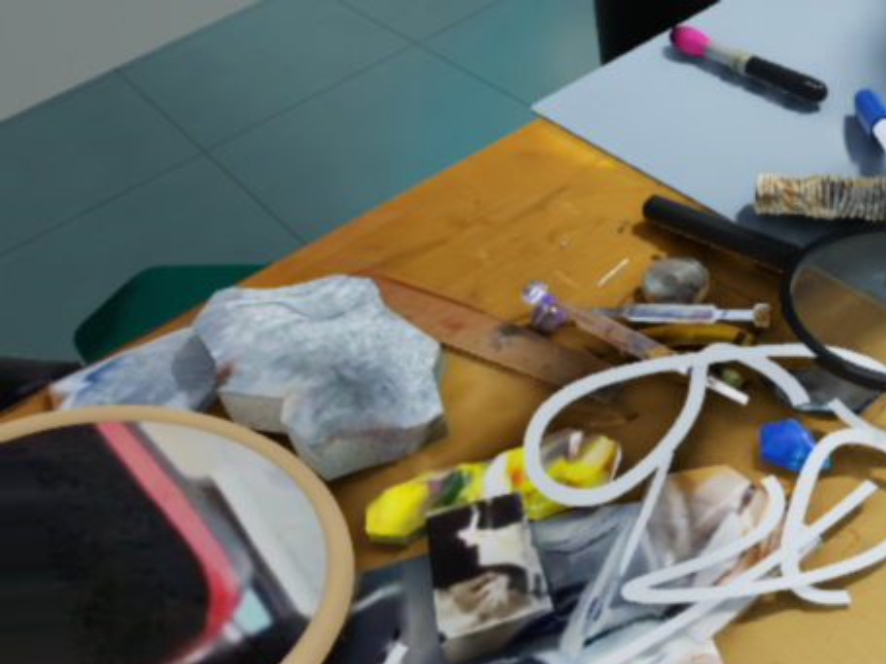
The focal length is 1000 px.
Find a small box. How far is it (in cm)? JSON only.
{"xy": [483, 571], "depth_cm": 31.6}
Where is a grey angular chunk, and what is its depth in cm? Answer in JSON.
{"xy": [296, 337], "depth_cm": 40.5}
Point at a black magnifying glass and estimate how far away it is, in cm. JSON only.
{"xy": [836, 287], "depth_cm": 37.9}
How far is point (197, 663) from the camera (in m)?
0.299
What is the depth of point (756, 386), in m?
0.374
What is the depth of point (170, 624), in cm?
30.9
